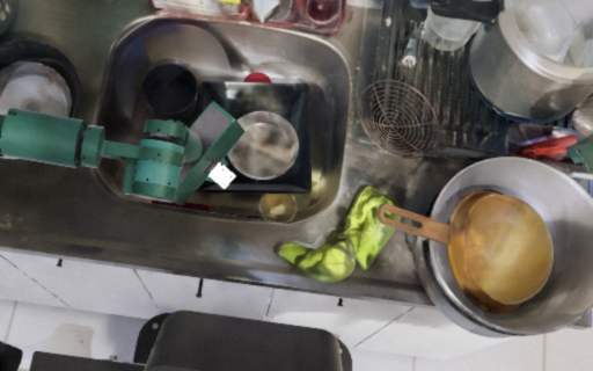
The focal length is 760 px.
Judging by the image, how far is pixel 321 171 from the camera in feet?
4.429

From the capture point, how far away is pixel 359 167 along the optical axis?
4.032 ft

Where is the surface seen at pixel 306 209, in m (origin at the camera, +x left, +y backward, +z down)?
(-0.017, -1.332, 0.042)

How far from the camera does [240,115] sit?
1.377 metres

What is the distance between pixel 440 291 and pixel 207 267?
351 mm

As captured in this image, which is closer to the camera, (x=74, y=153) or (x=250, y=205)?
(x=74, y=153)

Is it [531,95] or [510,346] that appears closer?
[531,95]

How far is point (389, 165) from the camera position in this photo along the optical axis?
1234 millimetres

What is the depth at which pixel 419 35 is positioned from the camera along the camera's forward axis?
1.300 meters

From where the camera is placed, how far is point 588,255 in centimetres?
111.2

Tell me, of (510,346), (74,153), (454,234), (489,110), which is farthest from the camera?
(510,346)

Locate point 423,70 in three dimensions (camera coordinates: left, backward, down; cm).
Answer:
(-21.4, -128.3, -19.5)

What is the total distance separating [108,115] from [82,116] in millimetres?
52

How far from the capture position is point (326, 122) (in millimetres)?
1381

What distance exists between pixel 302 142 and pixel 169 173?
441mm

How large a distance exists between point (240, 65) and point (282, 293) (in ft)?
1.381

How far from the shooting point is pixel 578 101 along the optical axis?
1.163m
